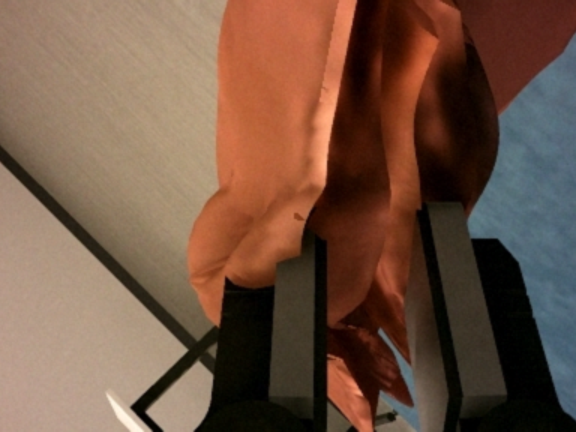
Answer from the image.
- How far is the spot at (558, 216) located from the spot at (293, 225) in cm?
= 37.6
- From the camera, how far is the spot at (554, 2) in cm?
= 17.6
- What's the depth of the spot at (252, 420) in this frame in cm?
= 9.7
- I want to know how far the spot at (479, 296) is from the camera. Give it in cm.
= 11.4
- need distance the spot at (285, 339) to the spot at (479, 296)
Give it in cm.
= 2.5
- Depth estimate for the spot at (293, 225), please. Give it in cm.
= 11.8
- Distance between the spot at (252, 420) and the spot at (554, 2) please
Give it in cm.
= 11.6
